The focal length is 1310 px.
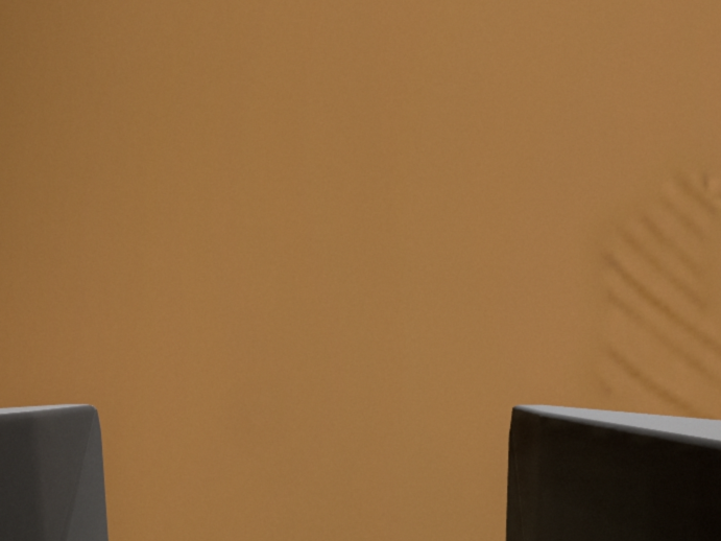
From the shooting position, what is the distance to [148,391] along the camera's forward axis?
0.196m

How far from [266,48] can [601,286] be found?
0.064 meters

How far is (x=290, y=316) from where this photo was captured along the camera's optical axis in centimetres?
19.8

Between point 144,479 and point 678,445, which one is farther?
point 144,479

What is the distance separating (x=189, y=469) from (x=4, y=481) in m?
0.128

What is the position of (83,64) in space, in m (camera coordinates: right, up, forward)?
(-0.042, 0.031, 0.201)

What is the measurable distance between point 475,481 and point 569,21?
0.074m

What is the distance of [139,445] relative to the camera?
19.5 centimetres

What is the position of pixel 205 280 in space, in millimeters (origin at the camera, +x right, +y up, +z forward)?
(-23, -1, 198)

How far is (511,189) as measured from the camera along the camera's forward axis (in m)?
0.203

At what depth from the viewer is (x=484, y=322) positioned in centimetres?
20.0

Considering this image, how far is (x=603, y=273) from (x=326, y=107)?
50 mm

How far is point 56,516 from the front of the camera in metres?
0.078

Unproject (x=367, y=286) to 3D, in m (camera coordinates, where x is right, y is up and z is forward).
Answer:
(0.001, -0.002, 0.200)

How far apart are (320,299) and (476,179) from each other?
0.100ft

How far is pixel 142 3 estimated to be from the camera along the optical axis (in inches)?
7.97

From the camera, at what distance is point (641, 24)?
0.208 metres

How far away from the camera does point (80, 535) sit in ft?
0.278

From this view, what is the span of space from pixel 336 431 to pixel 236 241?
32 millimetres
